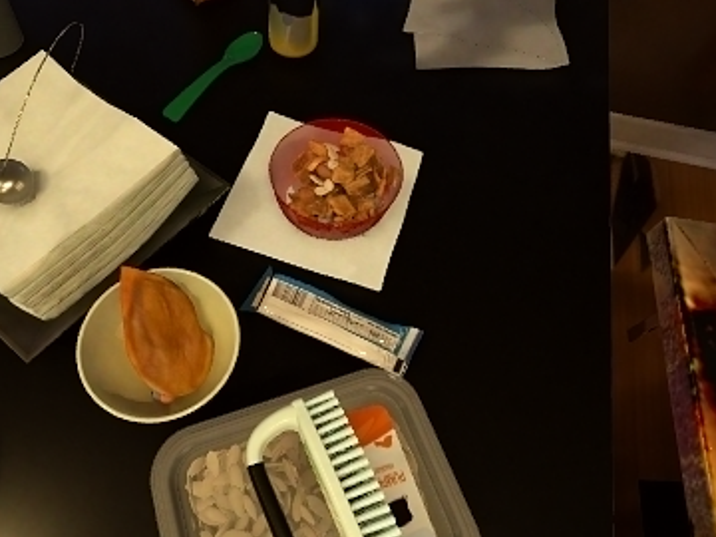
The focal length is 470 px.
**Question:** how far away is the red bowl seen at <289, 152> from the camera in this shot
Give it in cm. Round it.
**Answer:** Roughly 45 centimetres.

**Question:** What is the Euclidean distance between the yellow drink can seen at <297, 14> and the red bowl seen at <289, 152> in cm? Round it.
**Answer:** Roughly 16 centimetres.

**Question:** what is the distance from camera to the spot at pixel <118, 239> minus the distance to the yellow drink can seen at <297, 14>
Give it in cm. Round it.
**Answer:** Roughly -14 centimetres.

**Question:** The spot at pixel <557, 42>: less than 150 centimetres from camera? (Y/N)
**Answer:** Y.

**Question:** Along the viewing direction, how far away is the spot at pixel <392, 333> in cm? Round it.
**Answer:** Roughly 40 centimetres.

